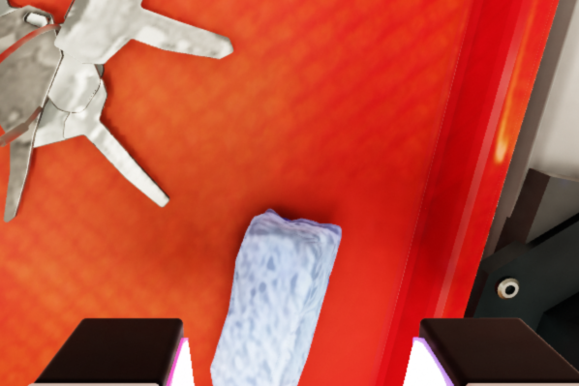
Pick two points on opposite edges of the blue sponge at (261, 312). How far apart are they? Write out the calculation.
Actual span ≈ 3.0 cm
Endpoints: (229, 304), (315, 327)
Span in the image = √((315 - 229)² + (327 - 304)²) = 89 px
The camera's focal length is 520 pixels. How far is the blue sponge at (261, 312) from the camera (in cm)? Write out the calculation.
Distance from the camera = focal length · actual span / span in the image = 520 · 3.0 / 89 = 17.5 cm
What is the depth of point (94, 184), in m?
0.17
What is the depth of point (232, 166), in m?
0.17
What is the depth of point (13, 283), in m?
0.18
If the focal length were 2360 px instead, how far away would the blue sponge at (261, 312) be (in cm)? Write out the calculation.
Distance from the camera = focal length · actual span / span in the image = 2360 · 3.0 / 89 = 79.6 cm
